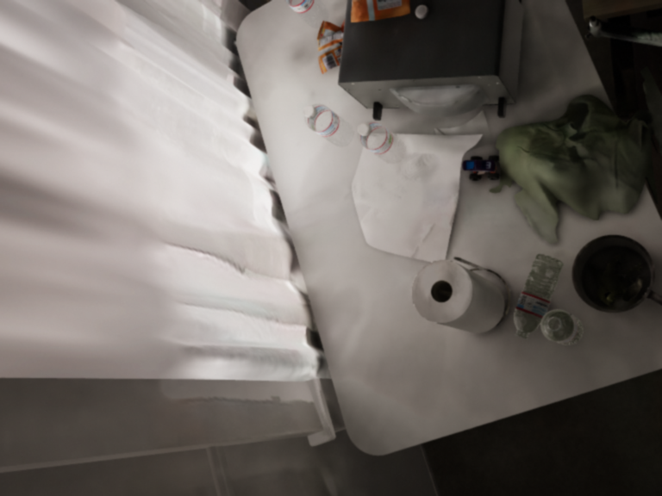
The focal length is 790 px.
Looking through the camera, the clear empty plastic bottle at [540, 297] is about 5.4 feet away.
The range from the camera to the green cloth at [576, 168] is 5.4 feet.
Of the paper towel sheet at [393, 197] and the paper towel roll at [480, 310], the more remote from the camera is the paper towel sheet.
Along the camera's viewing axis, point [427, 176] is 6.0 feet out.
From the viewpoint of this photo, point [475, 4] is 5.4 feet away.
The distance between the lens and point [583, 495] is 7.5 feet.
